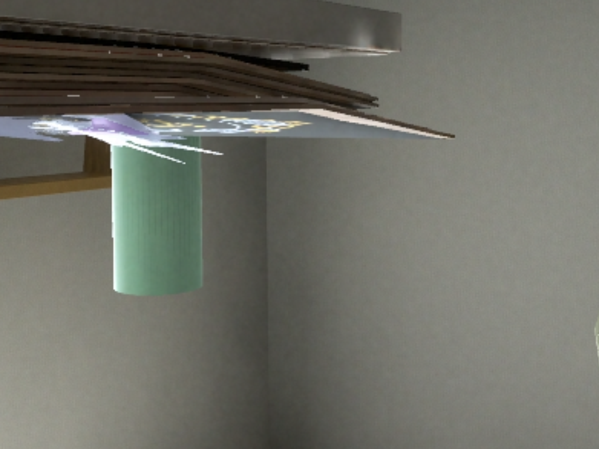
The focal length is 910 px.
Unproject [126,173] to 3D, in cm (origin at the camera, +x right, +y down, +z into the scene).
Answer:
(-27.6, -8.1, 144.7)

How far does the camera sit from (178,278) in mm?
1468

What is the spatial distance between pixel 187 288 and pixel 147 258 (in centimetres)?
8.4

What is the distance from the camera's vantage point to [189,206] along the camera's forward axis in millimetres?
1469

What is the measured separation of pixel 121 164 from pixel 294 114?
114.9 cm

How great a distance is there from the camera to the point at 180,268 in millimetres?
1468

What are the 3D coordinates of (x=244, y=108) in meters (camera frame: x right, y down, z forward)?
(-0.017, -0.036, 0.279)

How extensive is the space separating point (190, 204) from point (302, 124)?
1097mm

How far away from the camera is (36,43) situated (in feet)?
0.906

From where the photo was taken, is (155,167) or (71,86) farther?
(155,167)

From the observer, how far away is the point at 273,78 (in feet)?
1.256

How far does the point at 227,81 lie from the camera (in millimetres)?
369

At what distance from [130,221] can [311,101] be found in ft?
3.797

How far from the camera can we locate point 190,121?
1.330 ft

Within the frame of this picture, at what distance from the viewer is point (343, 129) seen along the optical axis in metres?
0.405

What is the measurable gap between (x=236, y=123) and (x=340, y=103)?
0.064 meters

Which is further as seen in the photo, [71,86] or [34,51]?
[71,86]

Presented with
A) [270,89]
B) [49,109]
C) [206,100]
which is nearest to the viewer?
[49,109]

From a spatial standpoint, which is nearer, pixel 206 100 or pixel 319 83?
pixel 206 100

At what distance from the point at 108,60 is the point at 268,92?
103 millimetres

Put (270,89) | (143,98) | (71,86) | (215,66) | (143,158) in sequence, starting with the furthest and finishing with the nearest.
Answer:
(143,158) → (270,89) → (215,66) → (71,86) → (143,98)

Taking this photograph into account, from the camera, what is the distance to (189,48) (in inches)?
14.51

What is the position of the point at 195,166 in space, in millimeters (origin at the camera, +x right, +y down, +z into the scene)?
(-169, -94, 1477)
